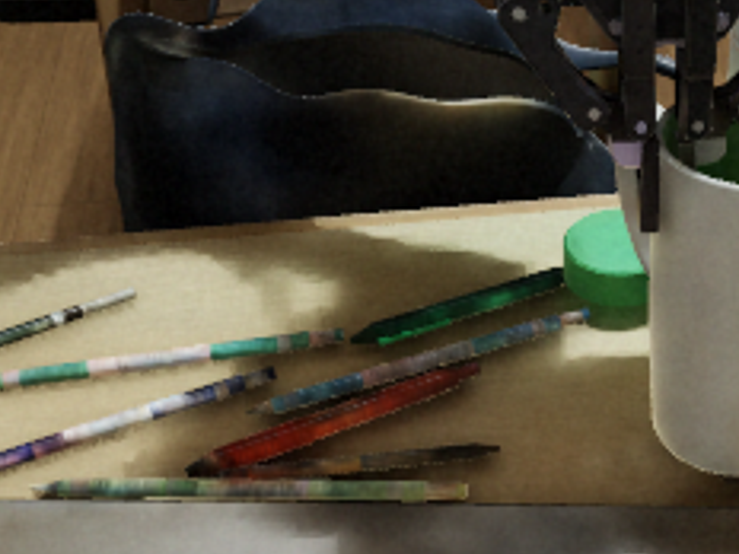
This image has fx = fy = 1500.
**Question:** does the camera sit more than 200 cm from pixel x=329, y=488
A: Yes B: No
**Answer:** B

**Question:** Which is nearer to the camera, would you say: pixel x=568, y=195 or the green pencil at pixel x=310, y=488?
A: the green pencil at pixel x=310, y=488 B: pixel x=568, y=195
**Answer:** A

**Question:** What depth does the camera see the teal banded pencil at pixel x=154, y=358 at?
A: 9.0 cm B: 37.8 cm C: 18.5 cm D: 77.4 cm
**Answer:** D

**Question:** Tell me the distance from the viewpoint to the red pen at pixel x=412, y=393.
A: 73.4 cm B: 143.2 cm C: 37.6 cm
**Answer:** A

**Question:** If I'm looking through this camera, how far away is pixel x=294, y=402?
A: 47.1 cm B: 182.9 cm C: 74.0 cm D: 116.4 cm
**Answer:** C

